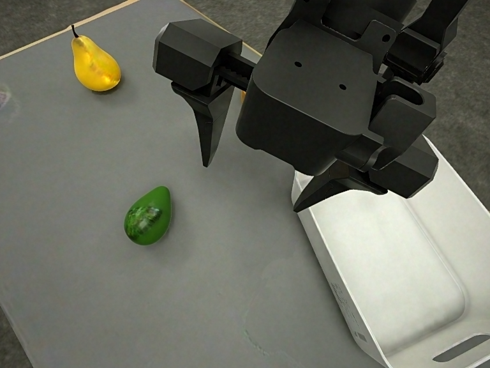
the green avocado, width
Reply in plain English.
Just about 0.078 m.
